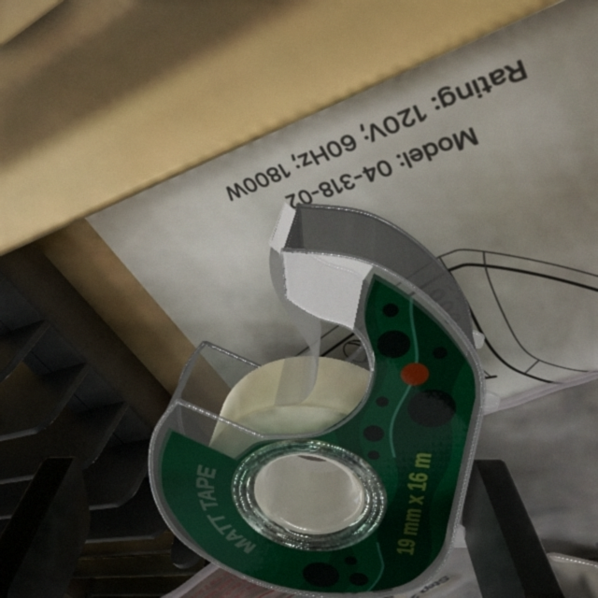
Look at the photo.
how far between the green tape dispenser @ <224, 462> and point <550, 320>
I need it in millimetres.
79 millimetres

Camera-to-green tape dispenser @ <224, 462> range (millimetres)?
140 millimetres

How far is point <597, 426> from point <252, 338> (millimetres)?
90 millimetres

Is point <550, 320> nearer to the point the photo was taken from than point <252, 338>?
yes

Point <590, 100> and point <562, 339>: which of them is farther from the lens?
point <562, 339>

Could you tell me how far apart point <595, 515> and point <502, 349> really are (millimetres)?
67 millimetres

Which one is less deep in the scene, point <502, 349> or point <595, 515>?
point <502, 349>

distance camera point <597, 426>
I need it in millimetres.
156 millimetres

